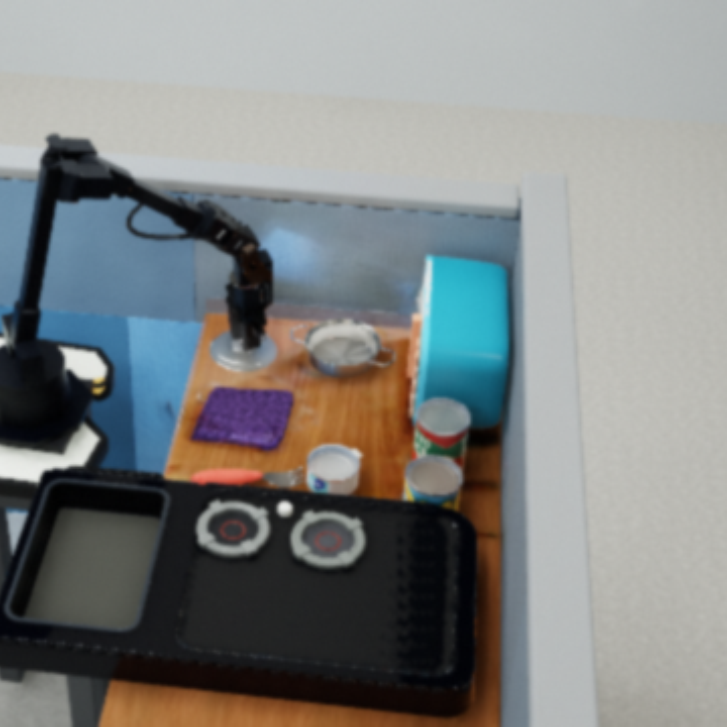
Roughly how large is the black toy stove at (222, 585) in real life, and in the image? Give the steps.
True size ≈ 52.4 cm
Opposite edges: (10, 562), (476, 614)
Apparent size = √((476 - 10)² + (614 - 562)²) = 469 px
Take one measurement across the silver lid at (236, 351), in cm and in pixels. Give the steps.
True size ≈ 9.1 cm
Opposite edges: (210, 349), (276, 356)
Apparent size = √((276 - 210)² + (356 - 349)²) = 66 px
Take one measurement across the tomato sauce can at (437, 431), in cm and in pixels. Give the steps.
True size ≈ 6.4 cm
Opposite edges: (416, 429), (468, 435)
Apparent size = √((468 - 416)² + (435 - 429)²) = 52 px
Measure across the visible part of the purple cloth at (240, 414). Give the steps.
True size ≈ 11.5 cm
Opposite edges: (202, 410), (288, 421)
Apparent size = √((288 - 202)² + (421 - 410)²) = 87 px
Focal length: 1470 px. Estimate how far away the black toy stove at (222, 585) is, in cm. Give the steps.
Distance = focal length × true size / apparent size = 1470 × 52.4 / 469 = 164.2 cm
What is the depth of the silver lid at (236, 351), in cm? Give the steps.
Distance = focal length × true size / apparent size = 1470 × 9.1 / 66 = 202.7 cm
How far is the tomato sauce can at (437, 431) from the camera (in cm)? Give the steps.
Distance = focal length × true size / apparent size = 1470 × 6.4 / 52 = 180.9 cm
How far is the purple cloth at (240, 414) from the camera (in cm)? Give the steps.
Distance = focal length × true size / apparent size = 1470 × 11.5 / 87 = 194.3 cm
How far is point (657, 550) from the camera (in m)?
2.760
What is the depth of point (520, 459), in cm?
163.2
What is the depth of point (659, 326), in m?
3.284
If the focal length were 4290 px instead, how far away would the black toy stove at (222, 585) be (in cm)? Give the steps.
Distance = focal length × true size / apparent size = 4290 × 52.4 / 469 = 479.3 cm
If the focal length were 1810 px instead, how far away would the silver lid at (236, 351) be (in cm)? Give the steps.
Distance = focal length × true size / apparent size = 1810 × 9.1 / 66 = 249.6 cm
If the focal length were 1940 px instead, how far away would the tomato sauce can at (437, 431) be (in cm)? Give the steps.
Distance = focal length × true size / apparent size = 1940 × 6.4 / 52 = 238.8 cm
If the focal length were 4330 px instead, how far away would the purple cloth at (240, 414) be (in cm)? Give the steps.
Distance = focal length × true size / apparent size = 4330 × 11.5 / 87 = 572.4 cm
